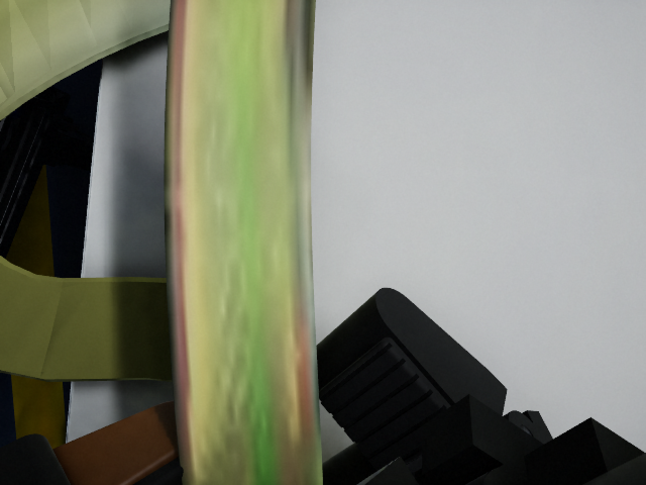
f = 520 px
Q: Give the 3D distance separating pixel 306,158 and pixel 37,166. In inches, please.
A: Roughly 31.5 in.
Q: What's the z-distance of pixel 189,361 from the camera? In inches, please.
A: It's 3.9 in away.
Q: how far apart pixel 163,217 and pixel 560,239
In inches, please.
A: Just about 4.5 in.
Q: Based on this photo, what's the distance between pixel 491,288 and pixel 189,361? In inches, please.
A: Just about 3.5 in.
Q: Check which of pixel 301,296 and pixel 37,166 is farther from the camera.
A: Pixel 37,166.
